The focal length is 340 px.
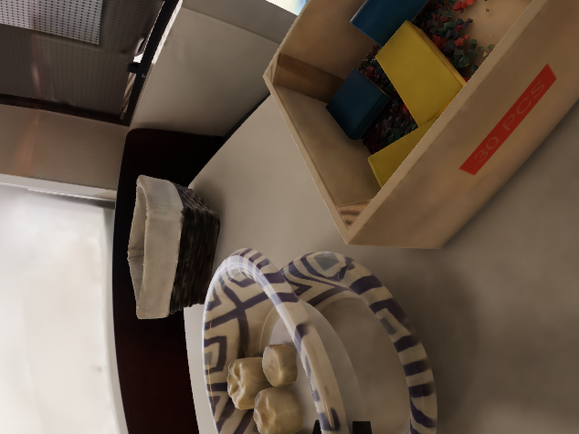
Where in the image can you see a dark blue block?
(355, 105)

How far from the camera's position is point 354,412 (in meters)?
0.113

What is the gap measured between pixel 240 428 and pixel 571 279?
20.1 cm

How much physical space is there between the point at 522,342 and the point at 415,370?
1.91 inches

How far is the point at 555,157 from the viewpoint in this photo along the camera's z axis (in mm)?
104

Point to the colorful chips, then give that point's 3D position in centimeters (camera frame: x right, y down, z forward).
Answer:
(446, 30), at (7.9, -9.9, 14.4)

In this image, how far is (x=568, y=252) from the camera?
97 mm

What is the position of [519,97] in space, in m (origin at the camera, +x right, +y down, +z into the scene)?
(0.072, -0.039, 0.084)

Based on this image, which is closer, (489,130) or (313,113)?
(489,130)

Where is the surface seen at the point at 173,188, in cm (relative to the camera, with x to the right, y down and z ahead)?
(-15.4, -3.6, 42.5)

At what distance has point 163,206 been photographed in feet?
1.131

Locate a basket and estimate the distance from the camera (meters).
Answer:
(181, 262), 0.366 meters

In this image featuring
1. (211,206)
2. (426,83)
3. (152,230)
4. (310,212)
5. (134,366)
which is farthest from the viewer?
(134,366)

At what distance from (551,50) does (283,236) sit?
0.746 ft

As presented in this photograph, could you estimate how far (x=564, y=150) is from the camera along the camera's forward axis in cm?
10.0

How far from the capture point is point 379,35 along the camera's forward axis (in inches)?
6.28

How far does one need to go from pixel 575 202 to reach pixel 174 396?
1.082 meters

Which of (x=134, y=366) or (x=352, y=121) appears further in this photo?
(x=134, y=366)

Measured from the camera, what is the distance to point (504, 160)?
0.109 metres

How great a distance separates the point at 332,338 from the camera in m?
0.132
